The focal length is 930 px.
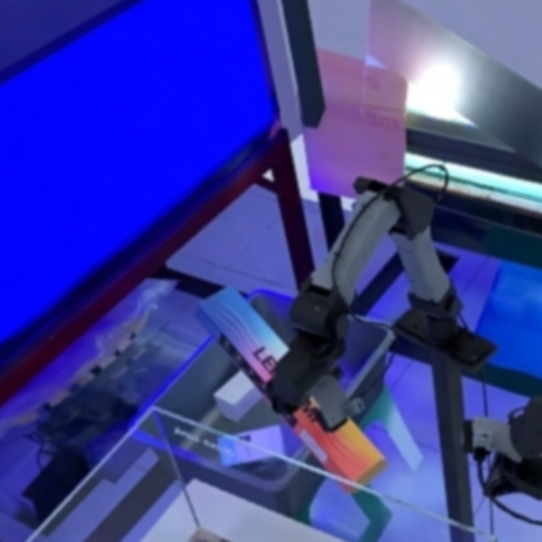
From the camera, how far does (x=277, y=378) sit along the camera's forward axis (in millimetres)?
1406

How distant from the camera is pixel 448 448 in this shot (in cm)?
199.1

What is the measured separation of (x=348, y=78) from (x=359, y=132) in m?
0.17

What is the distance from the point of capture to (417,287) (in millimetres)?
1668

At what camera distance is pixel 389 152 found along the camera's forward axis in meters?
2.21

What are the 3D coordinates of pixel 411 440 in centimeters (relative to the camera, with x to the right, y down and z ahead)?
(36.6, 44.4, 241.3)

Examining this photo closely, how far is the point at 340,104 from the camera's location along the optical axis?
7.662ft

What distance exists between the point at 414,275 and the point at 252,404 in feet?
2.11

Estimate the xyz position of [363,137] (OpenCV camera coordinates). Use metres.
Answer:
(0.226, -0.326, 2.267)

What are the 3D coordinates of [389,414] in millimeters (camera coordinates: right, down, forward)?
(288, 349, 2251)

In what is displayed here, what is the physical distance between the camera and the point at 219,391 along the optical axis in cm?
212.0

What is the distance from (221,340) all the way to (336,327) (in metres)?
0.31

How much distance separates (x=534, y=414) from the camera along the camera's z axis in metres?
1.12

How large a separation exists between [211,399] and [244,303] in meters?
0.52

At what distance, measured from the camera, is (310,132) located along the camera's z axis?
2.36 meters

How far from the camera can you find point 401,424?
2.33 metres
